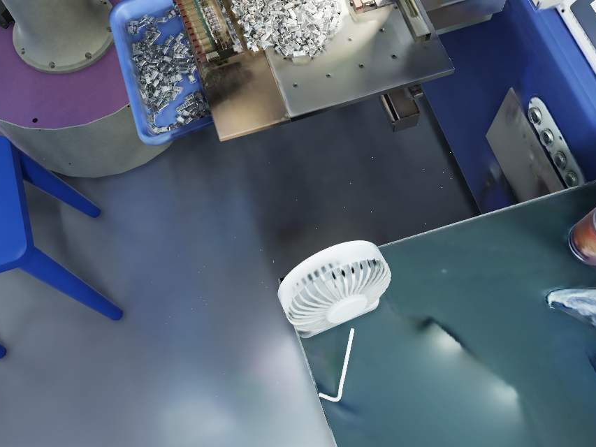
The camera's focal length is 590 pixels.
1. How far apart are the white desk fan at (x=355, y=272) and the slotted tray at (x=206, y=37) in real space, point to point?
roughly 0.41 m
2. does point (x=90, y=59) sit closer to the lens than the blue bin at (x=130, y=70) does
no
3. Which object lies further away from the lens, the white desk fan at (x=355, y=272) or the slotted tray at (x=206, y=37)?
the slotted tray
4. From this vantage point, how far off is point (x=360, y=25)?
roughly 0.87 m
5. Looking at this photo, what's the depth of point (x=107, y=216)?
roughly 1.63 m
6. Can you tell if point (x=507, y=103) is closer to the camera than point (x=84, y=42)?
yes
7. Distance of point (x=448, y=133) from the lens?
roughly 1.49 m
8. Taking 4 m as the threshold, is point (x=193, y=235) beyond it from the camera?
no
